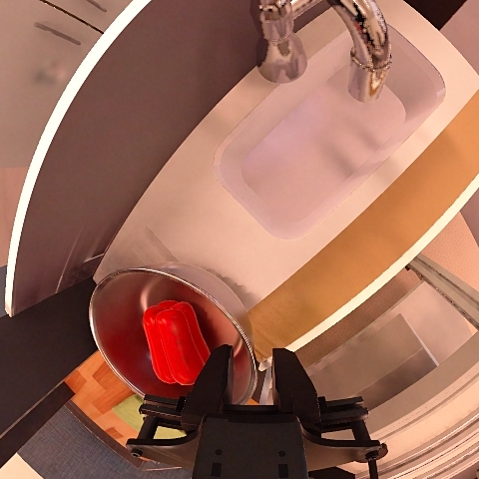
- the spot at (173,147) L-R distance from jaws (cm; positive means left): 5.3
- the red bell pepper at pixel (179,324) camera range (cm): 13.8
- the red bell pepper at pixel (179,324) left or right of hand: left
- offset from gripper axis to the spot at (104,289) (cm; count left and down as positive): [9.4, -3.5]
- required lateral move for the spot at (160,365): left
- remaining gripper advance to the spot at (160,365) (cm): 0.8
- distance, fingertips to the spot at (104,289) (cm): 10.1
